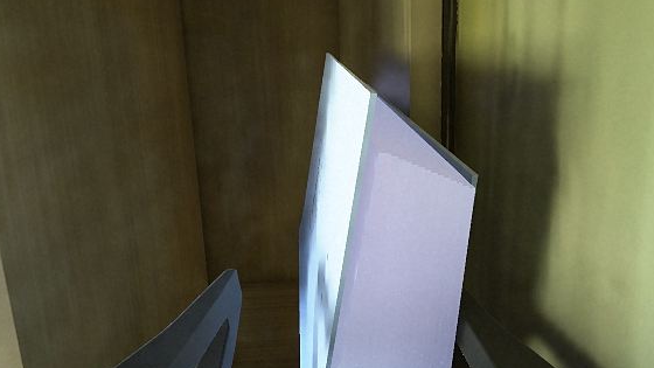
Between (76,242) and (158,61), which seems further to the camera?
(158,61)

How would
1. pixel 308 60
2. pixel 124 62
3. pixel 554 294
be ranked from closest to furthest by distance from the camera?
pixel 554 294 → pixel 124 62 → pixel 308 60

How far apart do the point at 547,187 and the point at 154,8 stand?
0.30m

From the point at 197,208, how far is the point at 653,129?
368 mm

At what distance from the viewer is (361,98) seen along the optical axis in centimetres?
7.9

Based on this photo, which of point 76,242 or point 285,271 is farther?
point 285,271

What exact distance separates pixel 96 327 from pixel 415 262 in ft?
0.59

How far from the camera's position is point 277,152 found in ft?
1.27

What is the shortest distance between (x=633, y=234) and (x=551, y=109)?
0.106ft

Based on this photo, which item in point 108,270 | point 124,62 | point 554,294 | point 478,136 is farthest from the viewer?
point 124,62

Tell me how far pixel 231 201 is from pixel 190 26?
6.56 inches

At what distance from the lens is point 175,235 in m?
0.32

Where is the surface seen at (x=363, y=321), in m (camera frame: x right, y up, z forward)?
(0.008, -0.031, 0.089)

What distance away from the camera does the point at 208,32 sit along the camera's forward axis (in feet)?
1.19

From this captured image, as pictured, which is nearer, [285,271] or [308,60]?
[308,60]

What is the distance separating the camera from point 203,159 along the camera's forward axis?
0.38 metres

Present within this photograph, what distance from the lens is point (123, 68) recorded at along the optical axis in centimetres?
23.8

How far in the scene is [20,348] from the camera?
145mm

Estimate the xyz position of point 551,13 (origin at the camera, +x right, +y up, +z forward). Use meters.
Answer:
(0.049, 0.037, 0.083)

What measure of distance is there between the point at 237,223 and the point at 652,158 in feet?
1.20

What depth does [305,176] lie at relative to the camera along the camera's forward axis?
0.39 m

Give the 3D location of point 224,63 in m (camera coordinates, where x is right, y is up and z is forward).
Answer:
(-0.095, 0.112, 0.368)

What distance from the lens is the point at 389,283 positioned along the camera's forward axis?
8.5 cm
